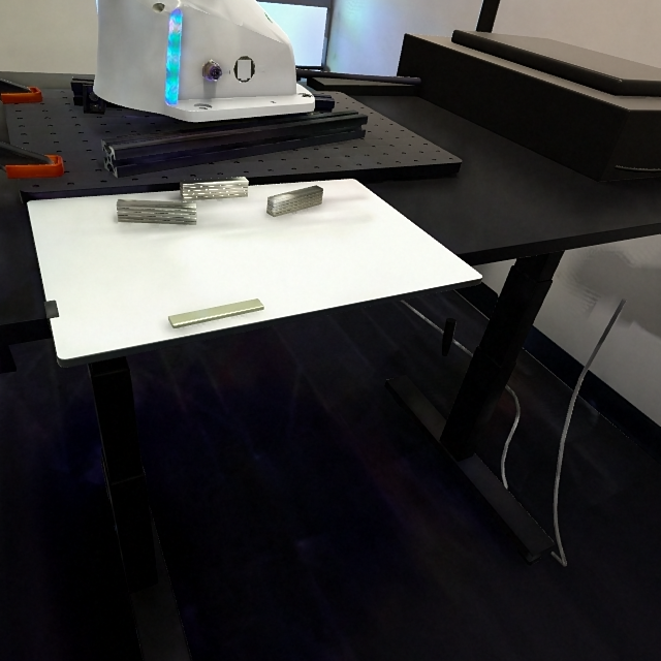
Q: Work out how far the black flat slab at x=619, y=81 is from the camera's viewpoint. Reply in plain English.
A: The depth is 26.2 inches.
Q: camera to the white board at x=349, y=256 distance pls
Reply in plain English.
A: It's 15.9 inches away.
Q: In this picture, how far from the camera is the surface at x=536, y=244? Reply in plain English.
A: Roughly 19.3 inches.
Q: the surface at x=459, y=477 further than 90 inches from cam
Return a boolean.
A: False
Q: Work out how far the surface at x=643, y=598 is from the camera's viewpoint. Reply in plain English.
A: Somewhere near 46.0 inches.
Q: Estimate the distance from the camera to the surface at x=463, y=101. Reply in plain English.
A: Roughly 33.1 inches from the viewpoint.
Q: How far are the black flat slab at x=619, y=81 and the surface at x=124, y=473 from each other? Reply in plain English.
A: Around 34.3 inches, point to point.
